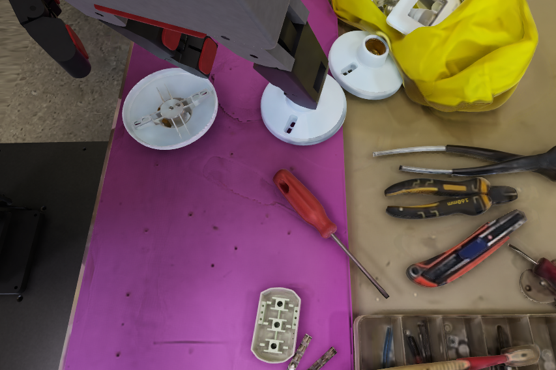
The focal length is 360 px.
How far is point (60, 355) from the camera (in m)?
0.674
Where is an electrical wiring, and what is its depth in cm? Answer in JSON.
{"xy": [315, 369], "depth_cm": 36.2}
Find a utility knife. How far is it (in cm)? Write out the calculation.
Location: (474, 252)
Opposite edges: (413, 283), (527, 219)
Apparent size = √((527 − 413)² + (283 − 219)²) = 131 px
Actual size ≈ 15.8 cm
Distance = focal length × actual size / apparent size = 360 × 15.8 / 131 = 43.4 cm
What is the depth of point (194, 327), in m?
0.383
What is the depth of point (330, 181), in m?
0.441
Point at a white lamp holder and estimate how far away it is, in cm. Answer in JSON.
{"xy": [365, 47], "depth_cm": 47.2}
